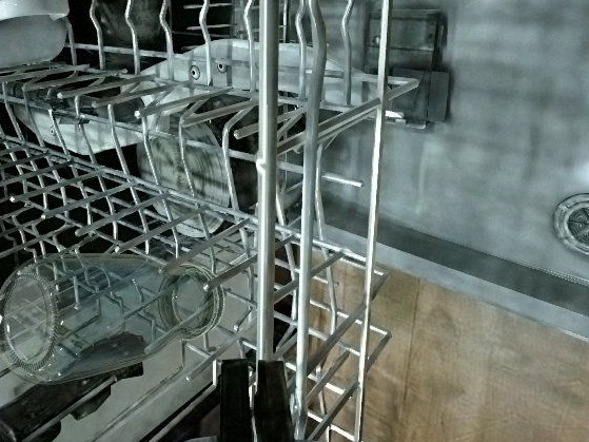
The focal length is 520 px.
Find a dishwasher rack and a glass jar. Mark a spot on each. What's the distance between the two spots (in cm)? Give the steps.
Dishwasher rack: pixel (116, 115), depth ≈ 45.2 cm
Glass jar: pixel (51, 314), depth ≈ 28.9 cm
Gap across the image ≈ 12.1 cm
Depth gap = 45.2 - 28.9 = 16.3 cm
Total distance = sqrt(gap across the image^2 + depth gap^2) = sqrt(12.1^2 + 16.3^2) = 20.3 cm
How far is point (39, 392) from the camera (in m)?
0.467
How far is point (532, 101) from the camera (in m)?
0.604
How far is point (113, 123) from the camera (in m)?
0.426
